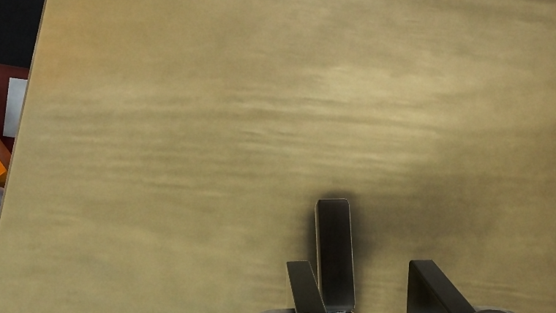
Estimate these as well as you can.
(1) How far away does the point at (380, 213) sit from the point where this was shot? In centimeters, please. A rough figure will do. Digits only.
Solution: 21
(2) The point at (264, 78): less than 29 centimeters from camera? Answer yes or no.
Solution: yes
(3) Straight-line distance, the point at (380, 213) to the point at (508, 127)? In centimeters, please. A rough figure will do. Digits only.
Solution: 6
